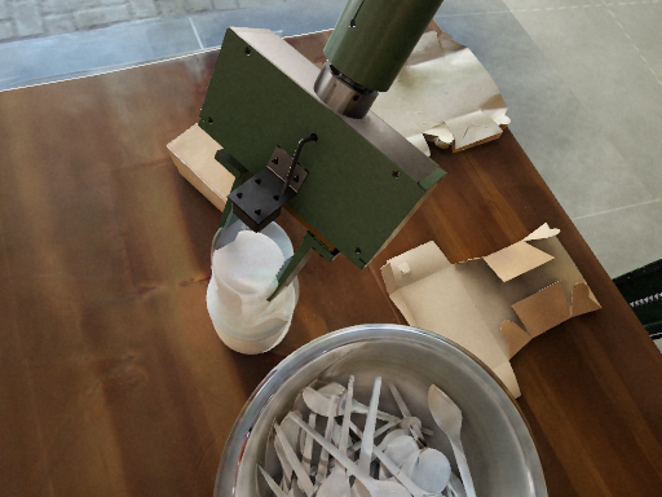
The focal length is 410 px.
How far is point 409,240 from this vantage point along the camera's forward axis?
0.603m

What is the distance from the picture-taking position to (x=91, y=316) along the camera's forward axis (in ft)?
1.626

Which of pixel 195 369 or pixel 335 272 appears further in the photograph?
pixel 335 272

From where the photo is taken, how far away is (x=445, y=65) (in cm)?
73.4

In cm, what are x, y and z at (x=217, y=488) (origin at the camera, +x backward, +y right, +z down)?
(-34.6, -9.4, 20.0)

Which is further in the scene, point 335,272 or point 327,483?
point 335,272

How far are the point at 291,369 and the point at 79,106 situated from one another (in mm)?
506

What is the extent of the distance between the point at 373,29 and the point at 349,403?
0.377m

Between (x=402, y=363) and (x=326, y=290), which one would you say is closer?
(x=402, y=363)

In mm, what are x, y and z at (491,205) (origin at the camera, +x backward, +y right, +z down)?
(-649, 252, -68)

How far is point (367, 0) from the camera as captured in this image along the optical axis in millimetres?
203

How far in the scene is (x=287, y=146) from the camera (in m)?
0.259

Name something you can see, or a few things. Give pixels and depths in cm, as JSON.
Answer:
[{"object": "white plastic spoon", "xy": [367, 448], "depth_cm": 43.5}, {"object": "flattened cardboard box", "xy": [495, 325], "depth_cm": 57.0}, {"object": "clear plastic cup", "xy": [242, 251], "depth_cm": 32.6}]

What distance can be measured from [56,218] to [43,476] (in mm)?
300

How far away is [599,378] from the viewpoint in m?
0.565

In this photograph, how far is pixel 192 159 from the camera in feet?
1.765

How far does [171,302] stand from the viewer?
516 mm

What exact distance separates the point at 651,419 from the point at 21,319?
0.804m
